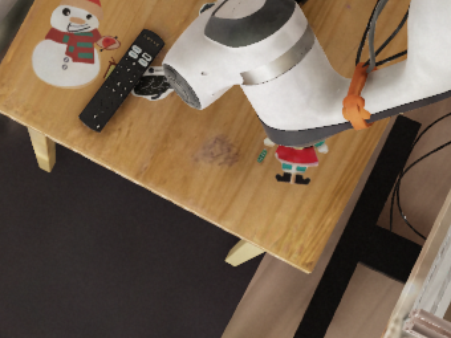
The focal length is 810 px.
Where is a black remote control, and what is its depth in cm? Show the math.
Pixel: (105, 112)
Opposite edges: (87, 127), (156, 34)
Size in pixels = sqrt((156 - 87)^2 + (127 - 34)^2) = 116 px
Real size: about 15.7 cm
Distance from the camera = focal length * real size / size in pixels = 810 * 15.7 / 116 = 109.6 cm
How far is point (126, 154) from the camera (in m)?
1.09
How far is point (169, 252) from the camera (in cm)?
160.4
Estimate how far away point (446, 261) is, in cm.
126.8
